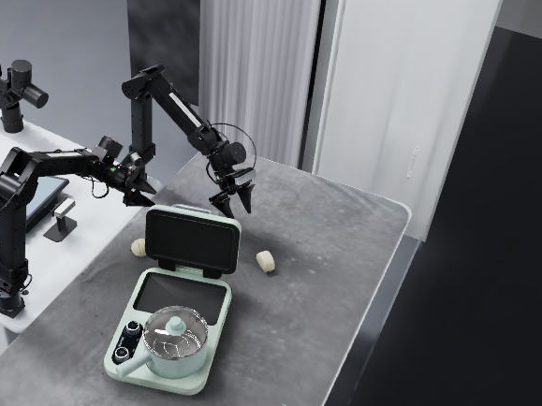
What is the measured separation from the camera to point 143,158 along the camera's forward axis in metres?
2.225

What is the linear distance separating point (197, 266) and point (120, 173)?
329 millimetres

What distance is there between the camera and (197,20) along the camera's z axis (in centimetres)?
362.2

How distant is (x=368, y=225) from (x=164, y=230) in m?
0.691

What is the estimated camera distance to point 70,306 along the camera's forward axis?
1958 mm

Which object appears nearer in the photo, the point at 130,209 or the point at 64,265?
the point at 64,265

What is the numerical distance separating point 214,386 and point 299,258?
1.674ft

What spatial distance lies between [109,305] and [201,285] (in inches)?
10.18

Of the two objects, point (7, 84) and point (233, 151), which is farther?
point (7, 84)

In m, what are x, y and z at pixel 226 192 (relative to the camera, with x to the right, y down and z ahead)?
(-0.130, -0.031, 2.084)

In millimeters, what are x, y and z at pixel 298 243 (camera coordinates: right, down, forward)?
(83, 125, 2206)

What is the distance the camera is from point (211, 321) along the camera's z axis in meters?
1.902

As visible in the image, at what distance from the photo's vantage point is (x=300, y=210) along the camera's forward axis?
2.318 metres

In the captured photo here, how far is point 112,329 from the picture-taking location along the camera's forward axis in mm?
1912

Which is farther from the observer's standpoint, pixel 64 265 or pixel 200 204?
pixel 200 204

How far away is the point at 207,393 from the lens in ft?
5.887

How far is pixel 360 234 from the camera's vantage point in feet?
7.410
